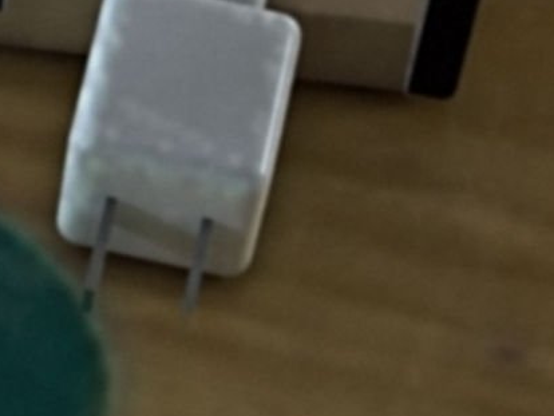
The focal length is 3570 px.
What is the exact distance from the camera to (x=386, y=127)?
49.5cm

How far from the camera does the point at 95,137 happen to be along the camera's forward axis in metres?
0.452

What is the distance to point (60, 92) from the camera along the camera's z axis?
490 mm

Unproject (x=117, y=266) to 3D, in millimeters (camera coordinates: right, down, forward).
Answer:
(-21, 8, 473)

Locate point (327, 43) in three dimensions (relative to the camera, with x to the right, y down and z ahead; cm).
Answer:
(0.7, -2.3, 49.1)

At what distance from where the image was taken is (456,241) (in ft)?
1.588

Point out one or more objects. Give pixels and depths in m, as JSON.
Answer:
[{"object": "charger", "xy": [182, 51], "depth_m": 0.460}]

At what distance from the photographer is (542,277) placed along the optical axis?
0.482 m

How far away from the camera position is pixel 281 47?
46.2cm

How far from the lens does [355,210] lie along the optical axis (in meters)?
0.485

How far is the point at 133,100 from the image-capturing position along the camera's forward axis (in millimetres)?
455
